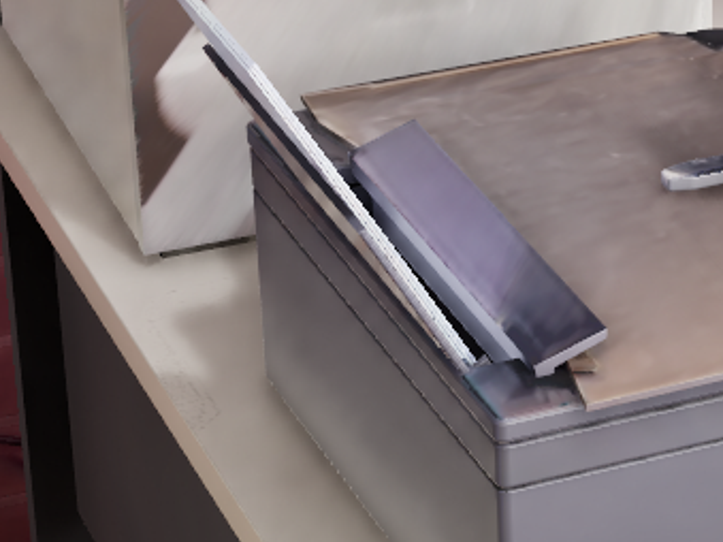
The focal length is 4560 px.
The camera is separated from the white paper at (299, 139) by 2.15 m.
The camera is separated from the spot at pixel (442, 540) by 2.30 m.
The camera is separated from the long slim bar at (707, 171) by 2.37 m.
